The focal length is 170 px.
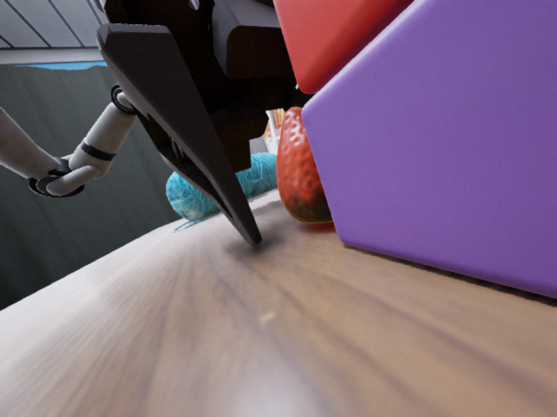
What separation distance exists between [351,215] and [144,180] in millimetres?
1957

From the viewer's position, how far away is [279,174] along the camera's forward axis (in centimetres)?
6.9

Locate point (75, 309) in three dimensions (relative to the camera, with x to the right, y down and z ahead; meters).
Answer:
(-0.098, 0.049, 0.081)

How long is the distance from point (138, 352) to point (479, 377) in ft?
0.193

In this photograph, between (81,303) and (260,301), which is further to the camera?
(81,303)

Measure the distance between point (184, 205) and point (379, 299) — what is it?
29.3 cm

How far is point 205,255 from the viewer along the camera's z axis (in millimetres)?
90

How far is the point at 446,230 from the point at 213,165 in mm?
62

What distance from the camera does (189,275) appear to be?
0.235ft

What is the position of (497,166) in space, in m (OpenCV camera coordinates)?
(0.026, -0.005, 0.020)

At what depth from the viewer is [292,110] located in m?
0.066

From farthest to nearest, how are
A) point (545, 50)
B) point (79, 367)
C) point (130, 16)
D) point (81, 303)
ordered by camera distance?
point (81, 303) > point (130, 16) > point (79, 367) > point (545, 50)

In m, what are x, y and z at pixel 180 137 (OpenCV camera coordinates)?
(-0.032, -0.023, 0.055)

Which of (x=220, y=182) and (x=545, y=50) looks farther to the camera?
(x=220, y=182)

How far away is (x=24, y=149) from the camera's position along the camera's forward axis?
13.88 inches

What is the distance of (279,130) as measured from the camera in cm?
89.1

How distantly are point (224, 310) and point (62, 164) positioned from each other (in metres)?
0.668

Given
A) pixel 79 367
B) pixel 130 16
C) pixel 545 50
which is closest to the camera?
pixel 545 50

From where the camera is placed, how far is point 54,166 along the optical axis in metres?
0.403

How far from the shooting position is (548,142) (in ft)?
0.055

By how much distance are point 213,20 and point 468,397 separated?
0.382 feet

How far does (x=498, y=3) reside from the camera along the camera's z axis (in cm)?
1.6
